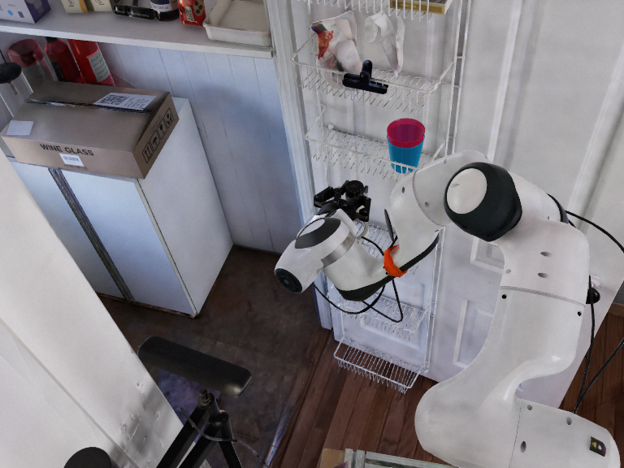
- the black bag clip at pixel [353, 83] observed depth: 3.7 feet
- distance camera to the red container at pixel [59, 49]: 6.2 feet
- the brown cardboard box at pixel [110, 119] camera range: 5.9 feet
